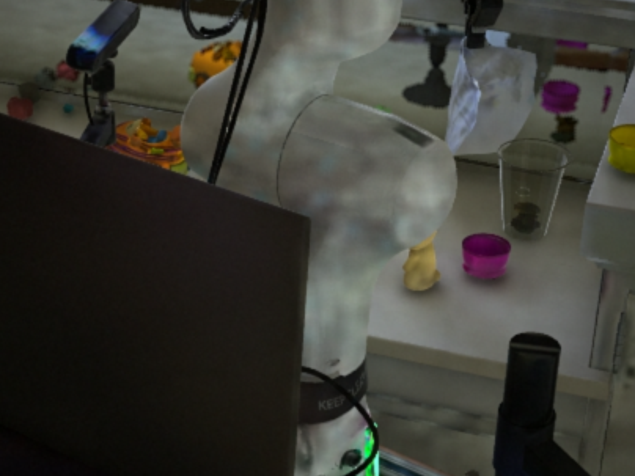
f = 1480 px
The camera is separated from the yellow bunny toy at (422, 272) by 1.74 m.
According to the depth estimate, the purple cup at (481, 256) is 1.75 m from the camera.
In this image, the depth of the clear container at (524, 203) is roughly 1.83 m.
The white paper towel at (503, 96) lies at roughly 1.89 m from the camera.
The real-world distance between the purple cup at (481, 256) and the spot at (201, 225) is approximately 0.85 m.
